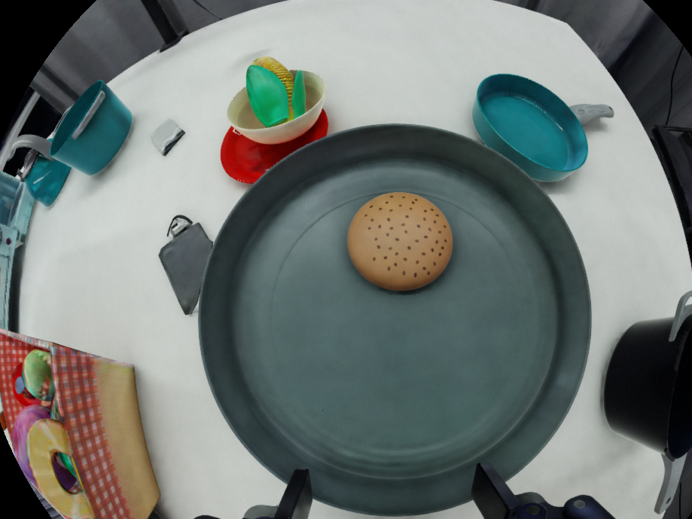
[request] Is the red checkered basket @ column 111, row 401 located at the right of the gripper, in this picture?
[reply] No
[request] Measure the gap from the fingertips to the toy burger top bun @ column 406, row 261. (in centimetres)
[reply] Measured from the fingertips, the toy burger top bun @ column 406, row 261 is 11.7 centimetres away.
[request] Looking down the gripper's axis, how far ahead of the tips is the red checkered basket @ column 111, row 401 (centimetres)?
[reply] Looking down the gripper's axis, the fingertips are behind the red checkered basket @ column 111, row 401 by 1.8 centimetres.
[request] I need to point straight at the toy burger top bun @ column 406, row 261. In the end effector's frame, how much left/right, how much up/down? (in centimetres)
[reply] To center the toy burger top bun @ column 406, row 261 on the tool axis, the gripper moves 0.9 centimetres right and 11.2 centimetres up.
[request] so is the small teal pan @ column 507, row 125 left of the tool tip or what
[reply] No
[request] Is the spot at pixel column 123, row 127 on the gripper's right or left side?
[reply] With the gripper as reference, the spot at pixel column 123, row 127 sits to the left.
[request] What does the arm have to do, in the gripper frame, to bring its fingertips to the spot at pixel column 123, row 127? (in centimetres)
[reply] The fingertips will meet the spot at pixel column 123, row 127 after a gripper-frame move of 32.0 centimetres left, 29.7 centimetres up and 6.8 centimetres forward.
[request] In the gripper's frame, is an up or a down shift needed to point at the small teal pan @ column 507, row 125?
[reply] For pointing at the small teal pan @ column 507, row 125, the required vertical shift in the gripper's own frame is up.
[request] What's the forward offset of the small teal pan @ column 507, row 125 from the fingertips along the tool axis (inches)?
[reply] The approach depth from the fingertips to the small teal pan @ column 507, row 125 is about 2.7 inches.
